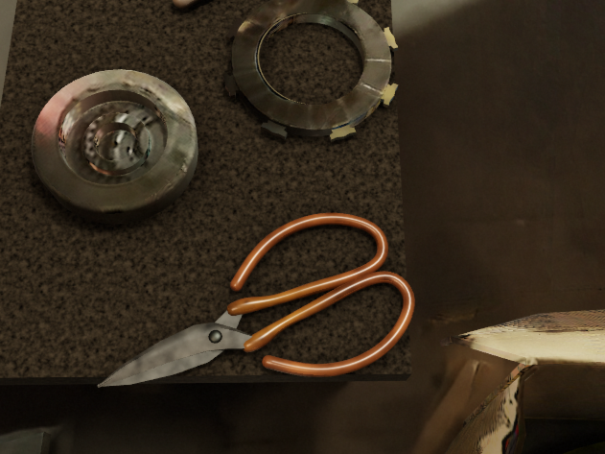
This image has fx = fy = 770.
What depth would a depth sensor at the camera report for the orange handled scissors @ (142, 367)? 18 in
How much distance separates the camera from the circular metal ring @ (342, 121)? 20 in
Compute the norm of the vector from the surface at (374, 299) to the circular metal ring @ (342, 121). 5 in
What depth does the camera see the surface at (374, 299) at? 19 in
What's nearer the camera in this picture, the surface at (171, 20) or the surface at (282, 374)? The surface at (282, 374)
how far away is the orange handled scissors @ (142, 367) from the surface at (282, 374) 3 in
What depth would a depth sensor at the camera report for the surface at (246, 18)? 22 in
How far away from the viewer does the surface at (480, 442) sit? 20 in
